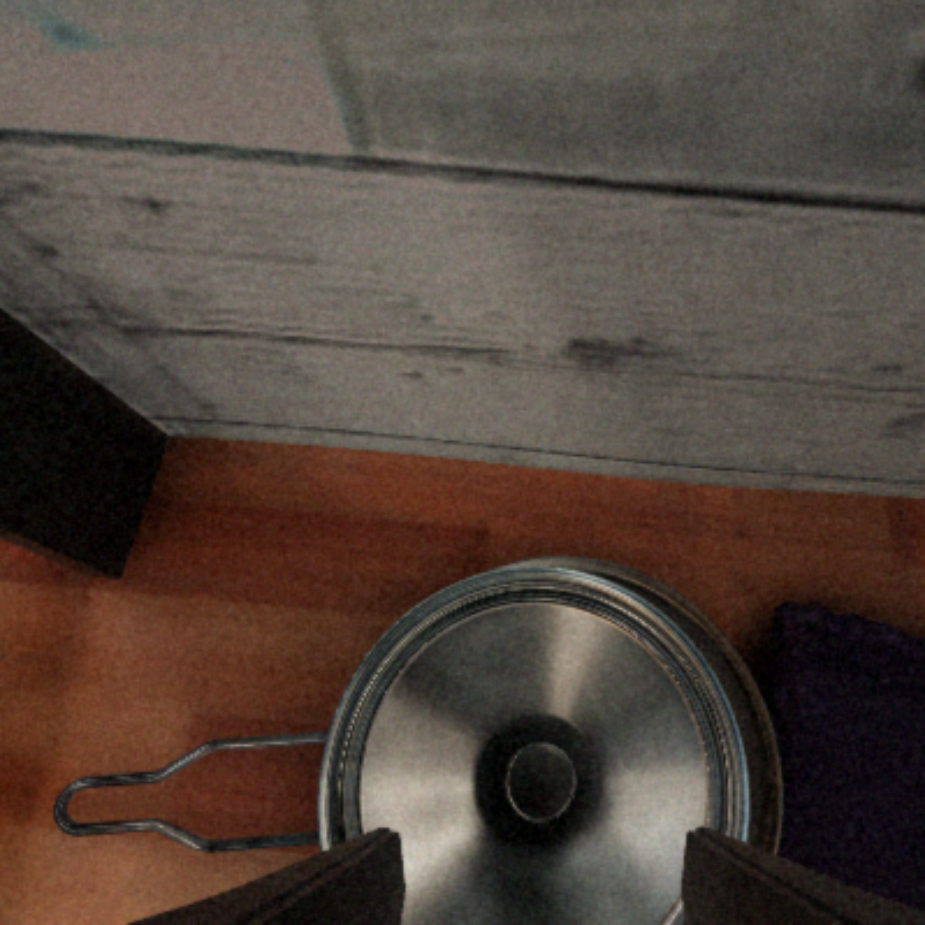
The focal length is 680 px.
### Let me know if the surface at 170,450 or the surface at 722,613 is nearer to the fingertips.
the surface at 722,613

### Distance and direction, both horizontal and vertical, from the gripper's aim to the surface at 221,861?
left: 8.0 cm, down: 7.5 cm

### How far is the surface at 221,861 from where the picture was taken?
about 17.0 cm

